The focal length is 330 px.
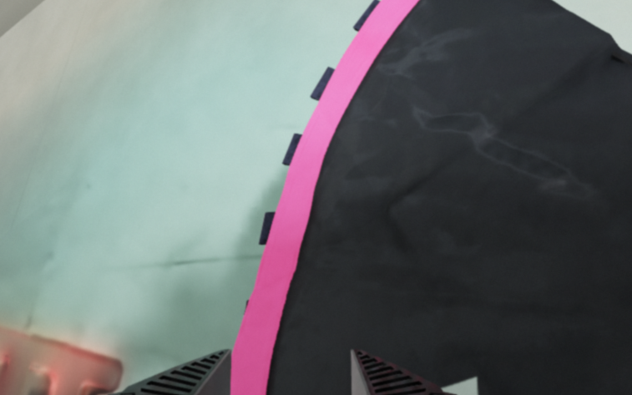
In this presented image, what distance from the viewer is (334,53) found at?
1034mm

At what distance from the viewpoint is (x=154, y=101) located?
4.792 feet

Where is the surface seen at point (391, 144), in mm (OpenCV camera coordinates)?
(64, -46, 280)

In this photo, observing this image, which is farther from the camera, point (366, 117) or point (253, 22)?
point (253, 22)

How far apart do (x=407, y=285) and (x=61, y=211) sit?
5.987ft

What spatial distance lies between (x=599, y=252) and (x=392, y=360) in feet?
0.434

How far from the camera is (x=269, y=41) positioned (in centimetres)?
120.9

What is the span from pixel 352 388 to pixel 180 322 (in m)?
0.986

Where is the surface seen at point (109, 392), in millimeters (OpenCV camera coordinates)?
(-650, 614, 1027)

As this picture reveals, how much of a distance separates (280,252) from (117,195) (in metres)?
1.325

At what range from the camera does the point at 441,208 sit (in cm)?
23.7

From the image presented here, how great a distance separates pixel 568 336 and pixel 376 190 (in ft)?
0.506

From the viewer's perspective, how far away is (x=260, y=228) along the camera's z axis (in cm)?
95.3

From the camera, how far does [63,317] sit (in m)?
1.266

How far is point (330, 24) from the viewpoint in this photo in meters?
1.085

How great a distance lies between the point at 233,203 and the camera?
1035 mm

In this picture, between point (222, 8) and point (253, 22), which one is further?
point (222, 8)

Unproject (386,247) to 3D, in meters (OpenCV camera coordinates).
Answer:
(0.054, 0.038, 0.251)

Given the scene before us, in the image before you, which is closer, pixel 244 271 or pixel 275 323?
pixel 275 323

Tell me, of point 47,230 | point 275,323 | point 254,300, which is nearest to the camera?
point 275,323

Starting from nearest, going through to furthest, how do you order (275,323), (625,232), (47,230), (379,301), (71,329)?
1. (625,232)
2. (379,301)
3. (275,323)
4. (71,329)
5. (47,230)

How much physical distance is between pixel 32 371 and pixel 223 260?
3.234 feet

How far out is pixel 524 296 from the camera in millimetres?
189
